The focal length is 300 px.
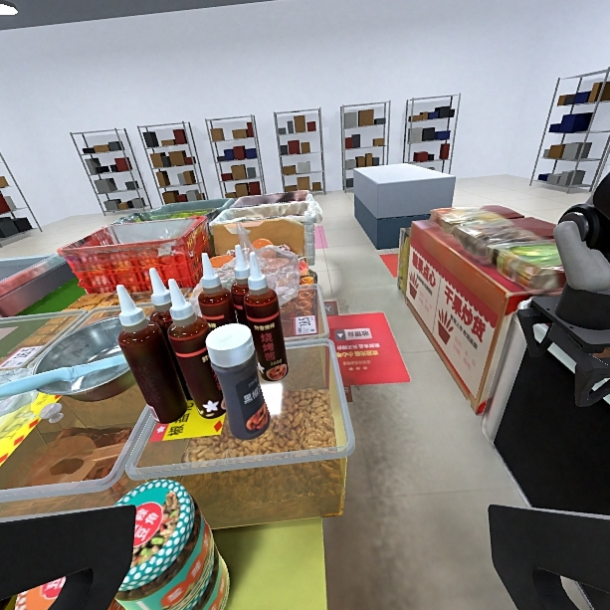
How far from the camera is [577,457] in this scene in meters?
0.903

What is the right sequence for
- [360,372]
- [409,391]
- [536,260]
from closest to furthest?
[536,260]
[409,391]
[360,372]

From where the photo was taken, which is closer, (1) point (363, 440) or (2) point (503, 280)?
(2) point (503, 280)

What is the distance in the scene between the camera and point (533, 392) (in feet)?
3.519

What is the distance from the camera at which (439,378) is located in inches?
69.43

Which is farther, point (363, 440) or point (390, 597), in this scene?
point (363, 440)

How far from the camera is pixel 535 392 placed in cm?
106.2

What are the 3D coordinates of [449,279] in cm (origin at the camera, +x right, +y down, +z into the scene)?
(81.8, -14.6, 168.8)

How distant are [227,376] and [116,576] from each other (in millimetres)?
280

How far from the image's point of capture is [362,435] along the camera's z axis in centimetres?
148.4

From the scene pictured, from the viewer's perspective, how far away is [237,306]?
0.474m

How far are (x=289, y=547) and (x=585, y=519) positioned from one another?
527 millimetres

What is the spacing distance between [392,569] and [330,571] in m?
0.213

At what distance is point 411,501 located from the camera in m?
1.201

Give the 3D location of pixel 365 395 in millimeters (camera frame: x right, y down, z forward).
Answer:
(347, 520, 1706)

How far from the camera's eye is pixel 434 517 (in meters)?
1.141

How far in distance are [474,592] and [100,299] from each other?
5.130 feet

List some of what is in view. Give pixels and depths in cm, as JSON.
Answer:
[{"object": "teal lidded glass jar", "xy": [139, 604], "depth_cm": 29.2}, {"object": "red sauce bottle", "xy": [165, 404], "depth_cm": 42.0}, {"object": "dark bottle", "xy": [243, 394], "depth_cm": 36.4}]
